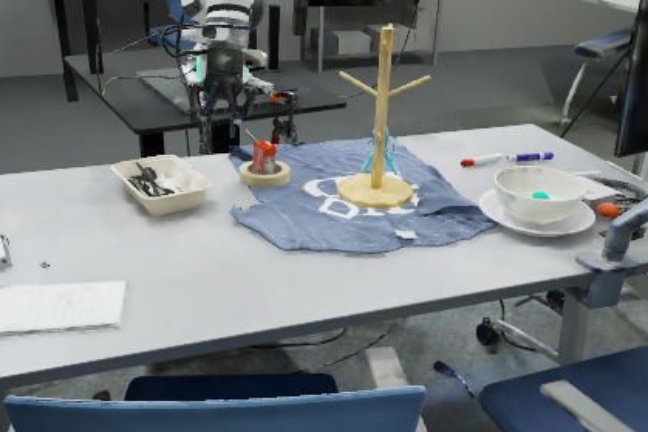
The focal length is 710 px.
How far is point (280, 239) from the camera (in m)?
1.319
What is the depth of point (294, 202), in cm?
147.9
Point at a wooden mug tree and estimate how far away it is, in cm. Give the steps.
Pixel: (393, 194)
Endpoints: (382, 208), (384, 28)
Size in pixels = sqrt((384 - 382)^2 + (208 - 28)^2) = 180 px
Real size: about 35.7 cm
Distance from the camera = focal length * real size / size in pixels = 710 * 35.7 / 180 = 140.8 cm
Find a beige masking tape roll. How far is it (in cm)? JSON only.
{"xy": [246, 177], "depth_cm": 154.3}
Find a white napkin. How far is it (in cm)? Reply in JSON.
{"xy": [6, 302], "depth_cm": 110.4}
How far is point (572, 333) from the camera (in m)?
1.862
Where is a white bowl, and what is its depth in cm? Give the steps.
Pixel: (563, 195)
Endpoints: (496, 195), (584, 195)
Size in pixels = 584 - 496 = 88 px
Real size: about 16.4 cm
Distance from the camera = focal length * real size / size in pixels = 710 * 16.4 / 88 = 132.3 cm
